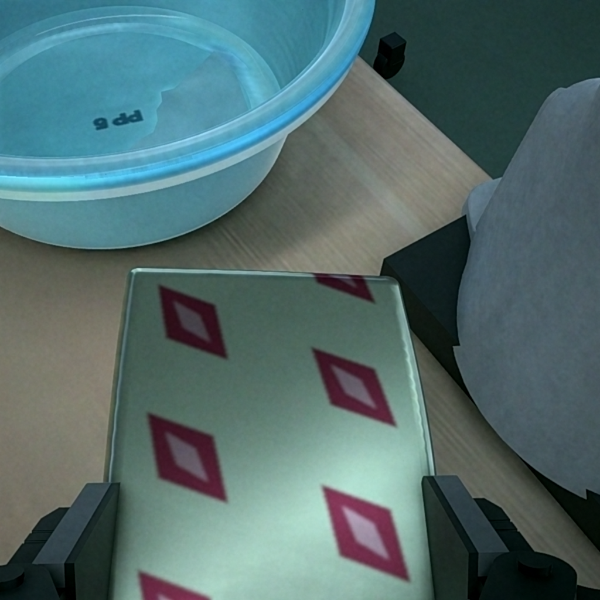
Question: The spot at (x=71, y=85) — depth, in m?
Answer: 0.384 meters

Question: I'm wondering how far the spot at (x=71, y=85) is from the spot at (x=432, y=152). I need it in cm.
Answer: 19.6 centimeters

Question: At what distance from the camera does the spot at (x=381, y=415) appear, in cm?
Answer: 15.9 centimeters

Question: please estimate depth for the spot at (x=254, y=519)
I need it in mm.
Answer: 144 millimeters

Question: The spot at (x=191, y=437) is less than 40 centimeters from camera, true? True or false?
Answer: true

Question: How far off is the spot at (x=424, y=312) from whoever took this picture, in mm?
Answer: 297 millimeters

